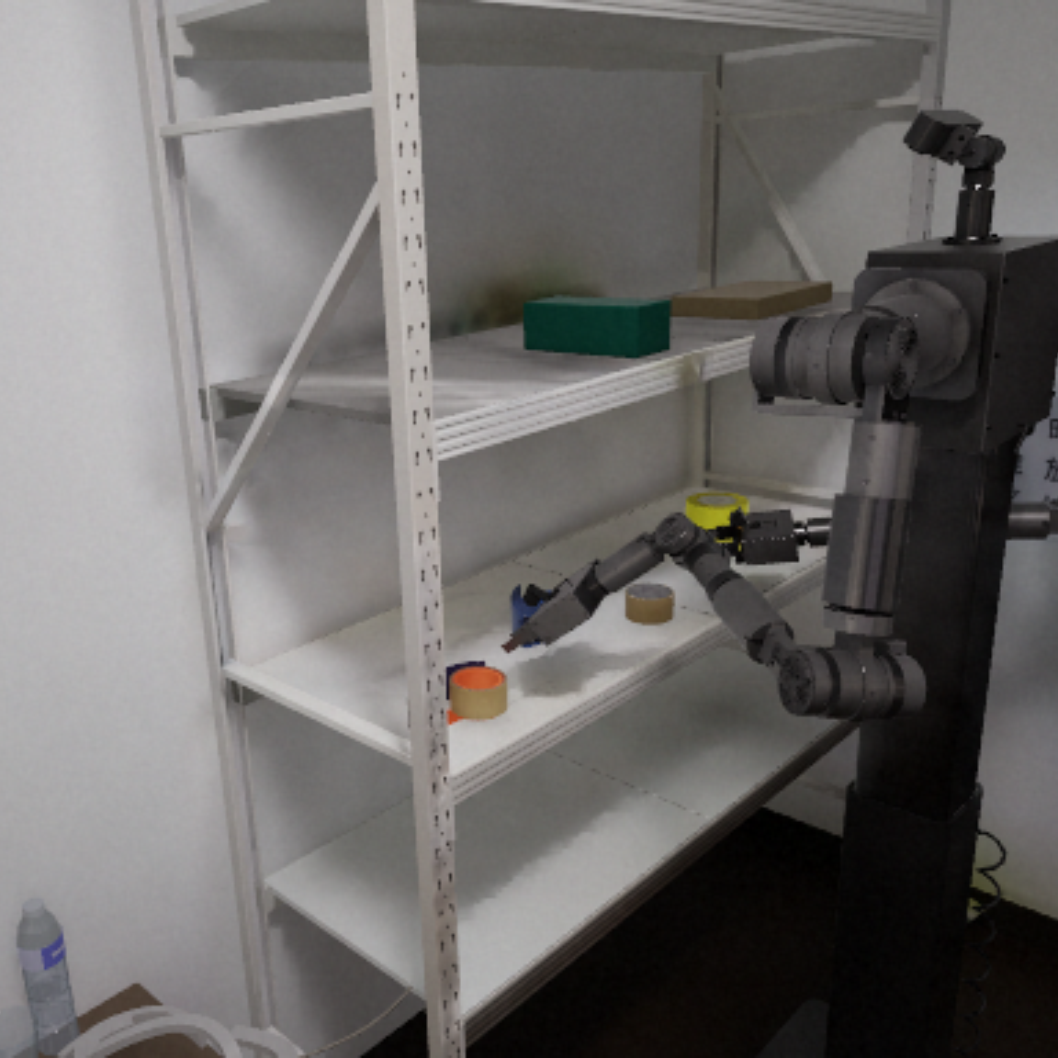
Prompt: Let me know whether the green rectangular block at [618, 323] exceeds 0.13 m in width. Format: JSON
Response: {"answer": false}

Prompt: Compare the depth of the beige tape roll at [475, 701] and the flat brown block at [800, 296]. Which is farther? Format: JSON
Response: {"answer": "flat brown block"}

